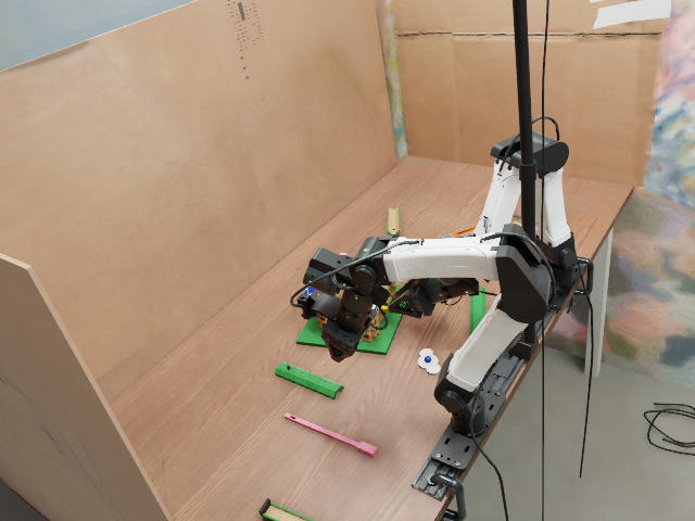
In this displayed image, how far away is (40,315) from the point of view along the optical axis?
1.496ft

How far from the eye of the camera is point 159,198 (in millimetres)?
1399

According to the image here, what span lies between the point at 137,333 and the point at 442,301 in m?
0.720

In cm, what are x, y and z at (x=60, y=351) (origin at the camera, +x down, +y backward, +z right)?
(7.2, -47.8, -22.8)

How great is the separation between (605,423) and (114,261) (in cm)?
164.9

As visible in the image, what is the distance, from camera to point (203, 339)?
5.063 feet

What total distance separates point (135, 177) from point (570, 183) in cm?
129.2

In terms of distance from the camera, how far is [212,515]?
3.636 ft

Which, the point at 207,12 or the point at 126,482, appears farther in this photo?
the point at 207,12

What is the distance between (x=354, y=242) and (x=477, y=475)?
0.863m

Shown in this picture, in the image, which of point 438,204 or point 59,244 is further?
point 438,204

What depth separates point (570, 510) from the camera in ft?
5.907

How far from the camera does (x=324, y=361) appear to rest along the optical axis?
1.398 metres

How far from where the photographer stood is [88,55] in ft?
3.925

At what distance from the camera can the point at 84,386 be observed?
0.495 m

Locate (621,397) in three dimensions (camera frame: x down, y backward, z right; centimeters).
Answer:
(48.2, -211.1, 96.2)

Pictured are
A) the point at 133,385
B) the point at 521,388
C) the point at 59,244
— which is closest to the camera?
the point at 59,244
